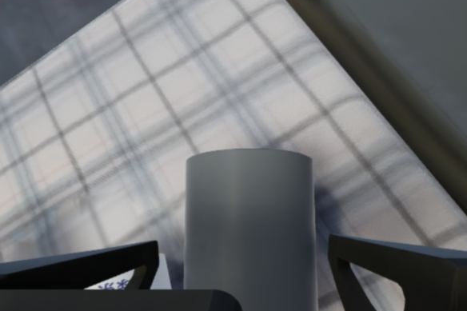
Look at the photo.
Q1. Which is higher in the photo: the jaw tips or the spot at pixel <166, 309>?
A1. The jaw tips

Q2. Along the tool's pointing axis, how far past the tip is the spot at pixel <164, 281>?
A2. 1.6cm

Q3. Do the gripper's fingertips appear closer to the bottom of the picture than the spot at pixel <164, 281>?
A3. No

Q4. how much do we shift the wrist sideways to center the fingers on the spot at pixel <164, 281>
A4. Left by 5.0cm

